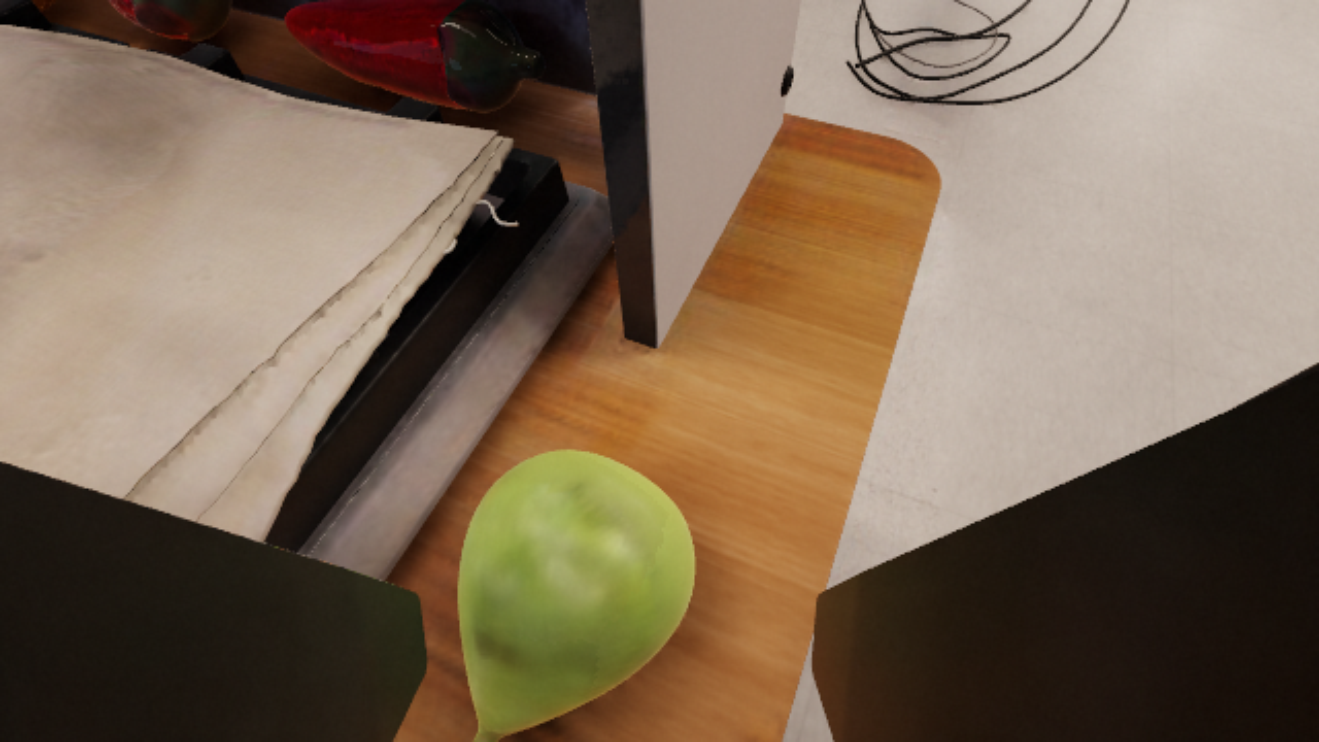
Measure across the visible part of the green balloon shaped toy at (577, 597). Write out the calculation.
Real size ≈ 3.5 cm
Edges: (558, 451), (591, 700)
Size in pixels = √((591 − 558)² + (700 − 451)²) = 251 px
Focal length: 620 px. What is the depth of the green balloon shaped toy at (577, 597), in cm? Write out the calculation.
Distance = focal length × real size ÷ size in pixels = 620 × 3.5 ÷ 251 = 8.6 cm
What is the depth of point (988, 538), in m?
0.04
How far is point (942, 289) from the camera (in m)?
0.85
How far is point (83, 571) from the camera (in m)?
0.03
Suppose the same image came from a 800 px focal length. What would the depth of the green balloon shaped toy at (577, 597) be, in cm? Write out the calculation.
Distance = focal length × real size ÷ size in pixels = 800 × 3.5 ÷ 251 = 11.2 cm
